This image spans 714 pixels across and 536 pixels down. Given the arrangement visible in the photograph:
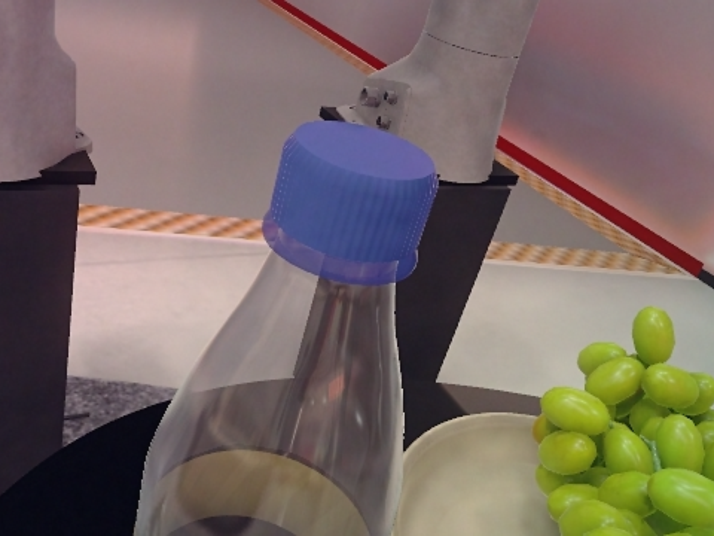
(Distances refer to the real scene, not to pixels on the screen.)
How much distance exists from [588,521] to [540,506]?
0.15 m

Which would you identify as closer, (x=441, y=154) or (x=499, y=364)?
(x=441, y=154)

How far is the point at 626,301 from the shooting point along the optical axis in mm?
1586

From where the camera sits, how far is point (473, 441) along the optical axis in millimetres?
408

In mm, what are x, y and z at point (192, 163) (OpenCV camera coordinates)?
(-381, -243, 1641)

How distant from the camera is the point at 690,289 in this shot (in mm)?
1731

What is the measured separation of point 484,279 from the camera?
1505mm

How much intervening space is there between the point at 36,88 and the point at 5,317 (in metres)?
0.21

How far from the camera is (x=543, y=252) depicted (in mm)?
1702

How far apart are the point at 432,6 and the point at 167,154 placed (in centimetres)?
101.3

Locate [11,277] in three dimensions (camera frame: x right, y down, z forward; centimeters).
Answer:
(-30.0, 0.8, 60.5)

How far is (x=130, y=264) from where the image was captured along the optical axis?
47.68 inches

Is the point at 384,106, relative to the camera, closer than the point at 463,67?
No

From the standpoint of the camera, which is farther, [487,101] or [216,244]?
[216,244]

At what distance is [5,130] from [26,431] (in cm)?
31.8

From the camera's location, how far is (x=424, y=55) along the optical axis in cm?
79.1

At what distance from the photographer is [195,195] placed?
59.04 inches
